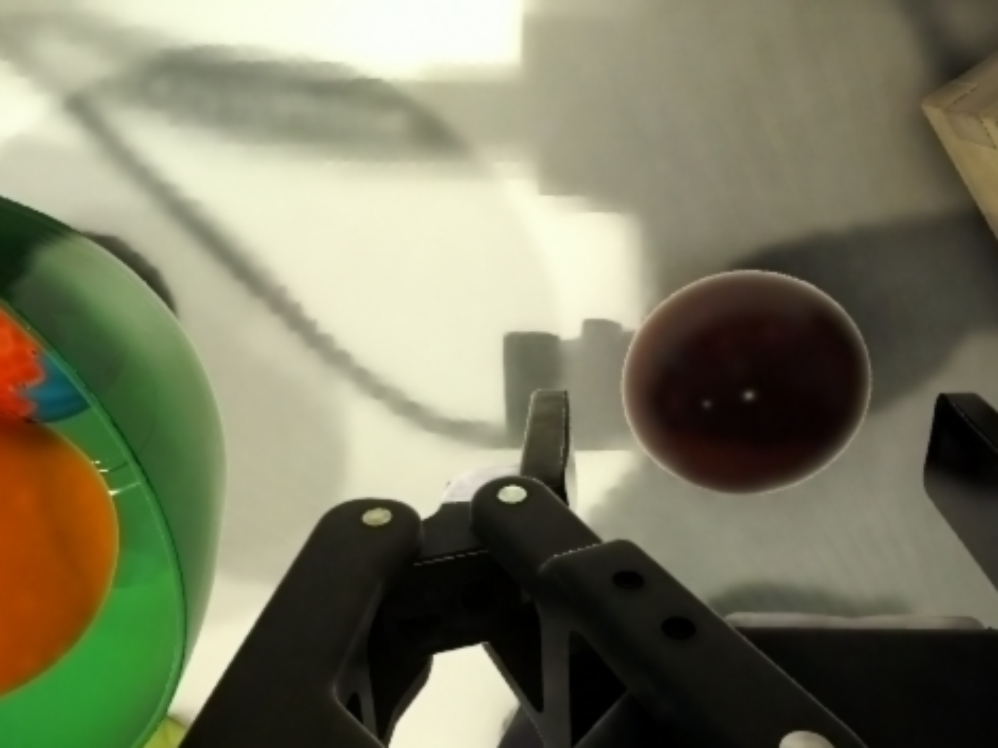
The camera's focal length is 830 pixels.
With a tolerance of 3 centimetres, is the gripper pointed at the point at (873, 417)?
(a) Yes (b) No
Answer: (b)
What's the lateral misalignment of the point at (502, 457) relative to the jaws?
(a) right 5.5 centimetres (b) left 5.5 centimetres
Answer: (b)
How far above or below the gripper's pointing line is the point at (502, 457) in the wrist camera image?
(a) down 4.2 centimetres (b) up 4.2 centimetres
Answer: (a)
